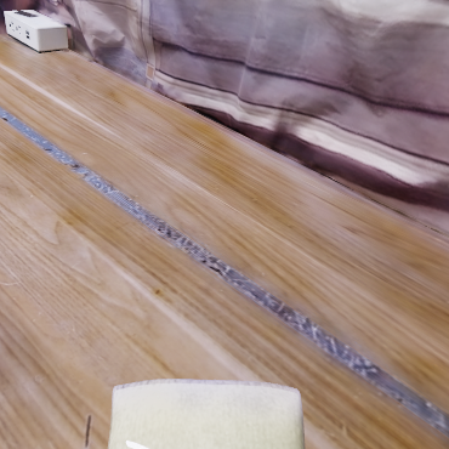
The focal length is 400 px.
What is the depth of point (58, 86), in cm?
72.1
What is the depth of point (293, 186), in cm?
55.2
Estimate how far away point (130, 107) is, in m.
0.688
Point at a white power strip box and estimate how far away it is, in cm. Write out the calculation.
Position in the image: (43, 32)
Opposite edges: (5, 15), (67, 47)
Size in the image = sqrt((67 - 5)**2 + (47 - 15)**2) = 70 px
Real size ~ 15.2 cm
Distance from the camera = focal length * real size / size in the image = 400 * 15.2 / 70 = 86.9 cm
